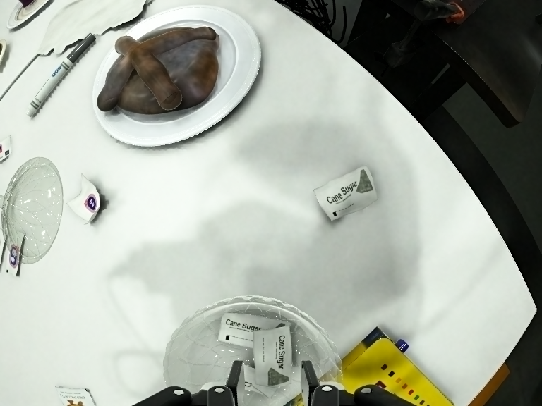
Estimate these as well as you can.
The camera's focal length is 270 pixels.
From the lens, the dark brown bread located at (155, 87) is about 0.198 metres away.
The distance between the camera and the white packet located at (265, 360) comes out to 0.178 metres.
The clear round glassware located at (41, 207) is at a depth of 0.203 metres.
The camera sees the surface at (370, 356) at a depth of 0.187 metres.
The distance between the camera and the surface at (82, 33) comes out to 0.256 metres.
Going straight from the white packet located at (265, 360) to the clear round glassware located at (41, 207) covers 0.260 metres.
